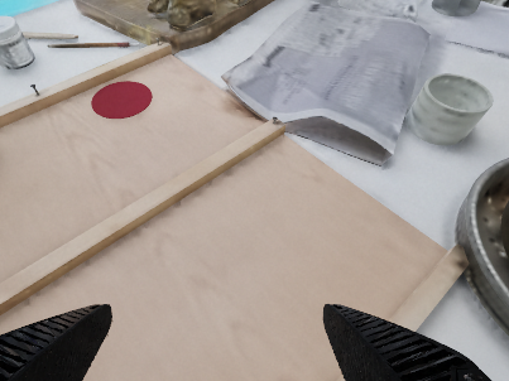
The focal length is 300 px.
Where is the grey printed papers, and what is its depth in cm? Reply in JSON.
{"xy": [351, 81], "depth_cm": 44.3}
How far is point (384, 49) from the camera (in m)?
0.486
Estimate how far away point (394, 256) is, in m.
0.321
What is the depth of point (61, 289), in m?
0.301
